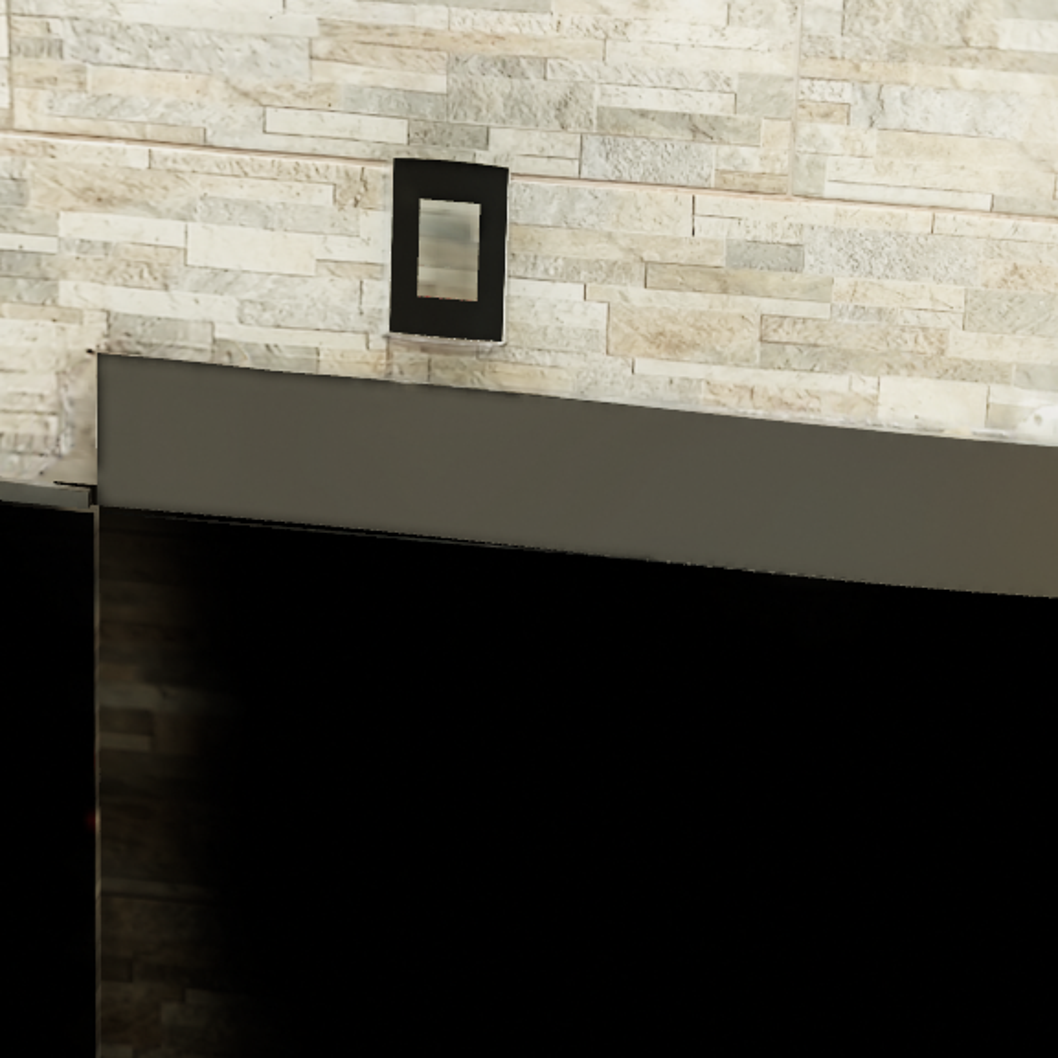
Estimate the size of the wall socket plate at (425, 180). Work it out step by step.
Real size ~ 13.2 cm
Opposite edges: (445, 337), (451, 160)
Size in pixels = sqrt((451 - 445)**2 + (337 - 160)**2) = 177 px
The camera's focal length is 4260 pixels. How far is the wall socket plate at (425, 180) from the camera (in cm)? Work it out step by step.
Depth = focal length * real size / size in pixels = 4260 * 13.2 / 177 = 317.7 cm
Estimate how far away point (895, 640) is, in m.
3.102
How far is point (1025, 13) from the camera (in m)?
2.912
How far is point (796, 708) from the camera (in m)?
3.130
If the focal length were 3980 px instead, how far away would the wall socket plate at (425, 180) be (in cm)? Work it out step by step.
Depth = focal length * real size / size in pixels = 3980 * 13.2 / 177 = 296.8 cm
